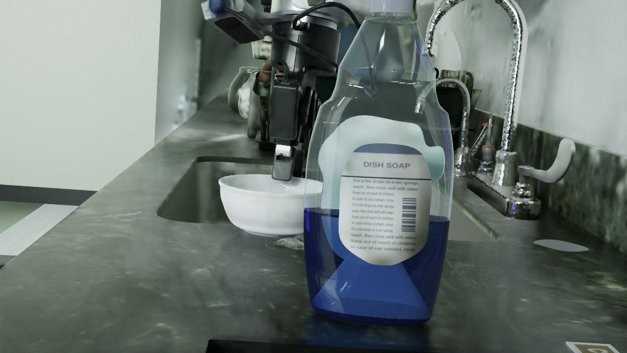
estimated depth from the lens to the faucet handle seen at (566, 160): 94.9 centimeters
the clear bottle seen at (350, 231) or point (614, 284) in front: the clear bottle seen at (350, 231)
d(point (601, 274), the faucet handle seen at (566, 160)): 20.3 centimeters
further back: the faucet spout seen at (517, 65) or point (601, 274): the faucet spout seen at (517, 65)
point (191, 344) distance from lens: 52.1 centimeters
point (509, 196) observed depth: 105.2 centimeters
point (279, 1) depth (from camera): 88.0 centimeters
